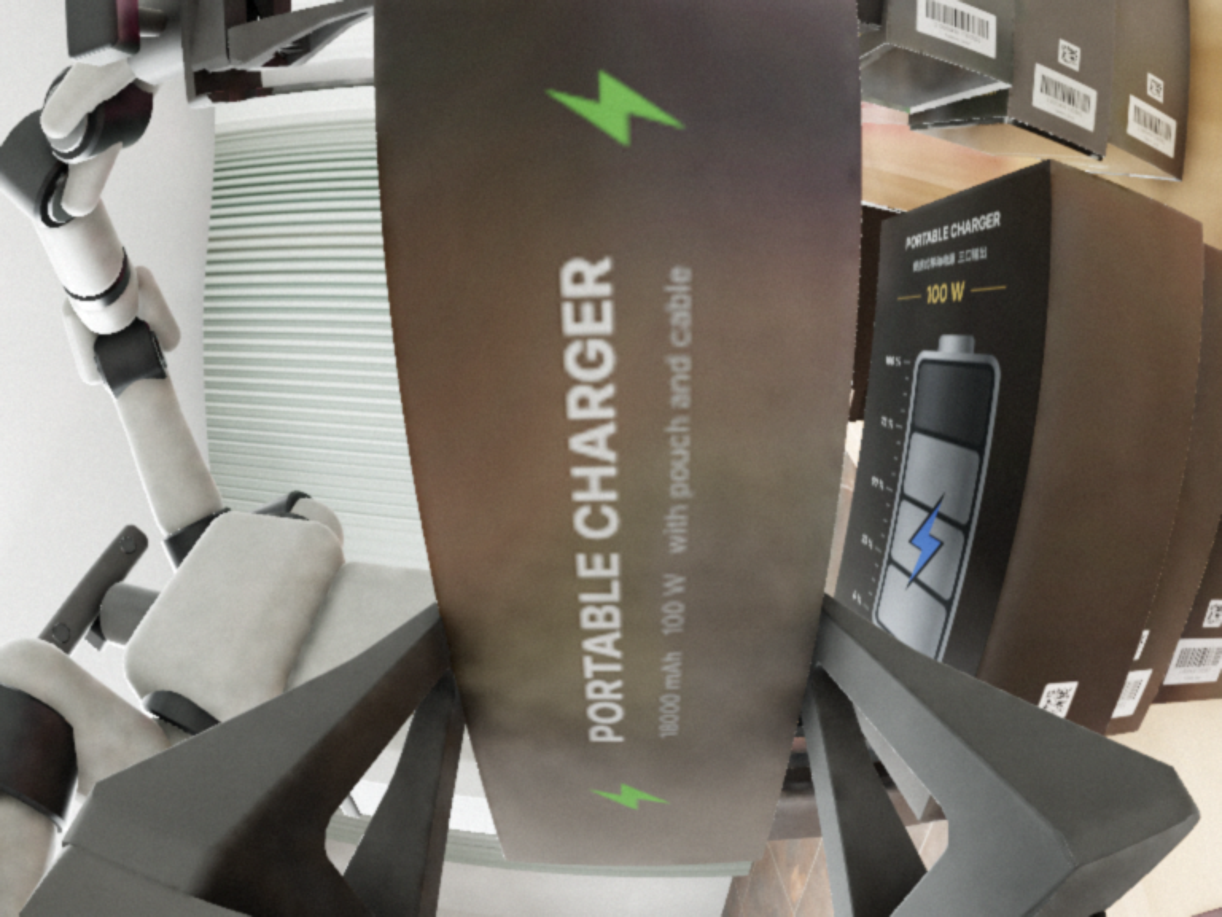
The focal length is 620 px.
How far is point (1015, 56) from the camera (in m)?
0.182
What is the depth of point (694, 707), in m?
0.101
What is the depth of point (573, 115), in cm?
6.6
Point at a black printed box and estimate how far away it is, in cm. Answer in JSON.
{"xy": [614, 661], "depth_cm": 9.7}
